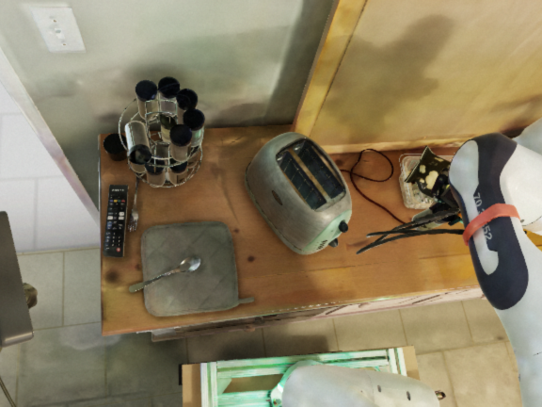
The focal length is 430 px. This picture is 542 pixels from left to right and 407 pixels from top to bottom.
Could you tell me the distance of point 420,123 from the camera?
1.091 m

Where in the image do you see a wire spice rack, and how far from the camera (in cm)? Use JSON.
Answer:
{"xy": [158, 148], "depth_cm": 108.0}

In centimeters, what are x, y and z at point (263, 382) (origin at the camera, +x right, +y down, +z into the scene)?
(-1.8, 43.8, 105.6)

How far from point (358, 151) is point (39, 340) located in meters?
1.421

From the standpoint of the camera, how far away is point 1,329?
1.628 ft

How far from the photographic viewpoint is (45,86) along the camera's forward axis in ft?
2.993

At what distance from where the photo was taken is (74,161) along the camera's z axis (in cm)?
124.8

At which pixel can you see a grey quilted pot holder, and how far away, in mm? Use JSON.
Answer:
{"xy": [160, 251], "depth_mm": 984}

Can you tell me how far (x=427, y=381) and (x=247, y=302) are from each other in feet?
4.214

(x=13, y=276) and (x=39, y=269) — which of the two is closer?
(x=13, y=276)

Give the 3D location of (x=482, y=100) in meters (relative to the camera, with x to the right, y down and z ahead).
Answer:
(0.502, -0.245, 1.036)

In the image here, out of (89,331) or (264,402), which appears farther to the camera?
(89,331)

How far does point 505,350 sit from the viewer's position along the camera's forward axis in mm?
2000

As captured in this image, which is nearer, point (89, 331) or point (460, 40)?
point (460, 40)

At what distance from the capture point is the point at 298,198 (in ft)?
2.942

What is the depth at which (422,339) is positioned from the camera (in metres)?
1.947

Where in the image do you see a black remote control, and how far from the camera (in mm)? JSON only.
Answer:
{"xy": [117, 205], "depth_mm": 989}

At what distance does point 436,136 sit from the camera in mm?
1163

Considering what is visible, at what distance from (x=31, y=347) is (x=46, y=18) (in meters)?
1.384

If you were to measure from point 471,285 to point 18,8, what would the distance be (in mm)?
1139

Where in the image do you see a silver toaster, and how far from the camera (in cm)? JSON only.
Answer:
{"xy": [281, 191], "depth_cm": 91.5}
